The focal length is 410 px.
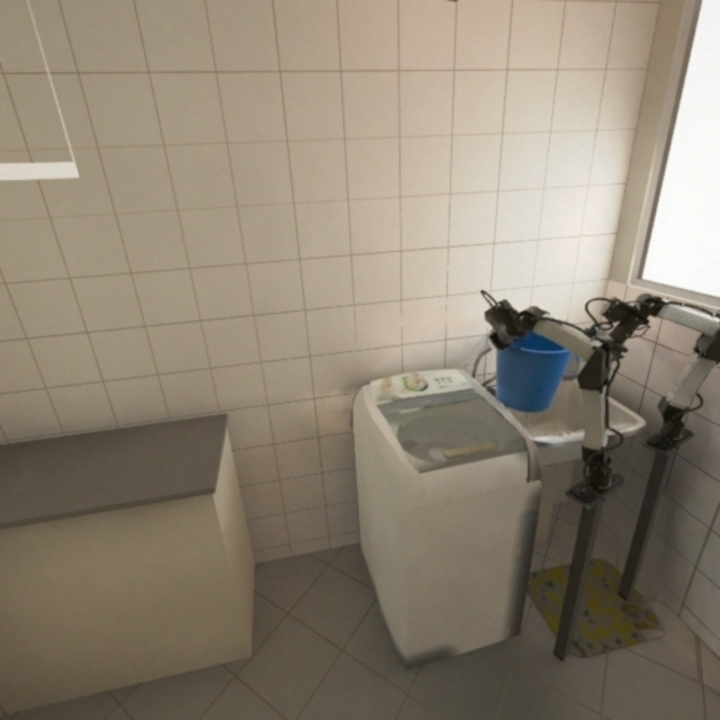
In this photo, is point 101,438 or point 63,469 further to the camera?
point 101,438

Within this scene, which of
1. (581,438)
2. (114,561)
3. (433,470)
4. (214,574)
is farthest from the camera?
(581,438)

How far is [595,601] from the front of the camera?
184.6cm

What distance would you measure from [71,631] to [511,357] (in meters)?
1.854

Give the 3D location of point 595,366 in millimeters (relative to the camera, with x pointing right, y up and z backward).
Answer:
(667, -18, -1168)

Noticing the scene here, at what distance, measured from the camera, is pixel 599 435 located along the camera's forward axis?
1.242 meters

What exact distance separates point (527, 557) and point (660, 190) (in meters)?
1.531

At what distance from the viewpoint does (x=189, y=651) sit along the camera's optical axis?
5.334ft

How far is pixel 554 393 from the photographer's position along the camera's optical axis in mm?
1541

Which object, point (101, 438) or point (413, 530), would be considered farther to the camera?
point (101, 438)

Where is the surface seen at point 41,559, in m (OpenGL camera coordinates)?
(-1.036, -0.648, -1.339)

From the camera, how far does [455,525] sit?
137.2 centimetres

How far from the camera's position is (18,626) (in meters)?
1.419

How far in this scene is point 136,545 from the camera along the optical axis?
1392 mm

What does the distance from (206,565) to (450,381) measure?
3.839 feet

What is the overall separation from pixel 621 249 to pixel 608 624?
1.618m

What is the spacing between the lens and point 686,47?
1.464 meters
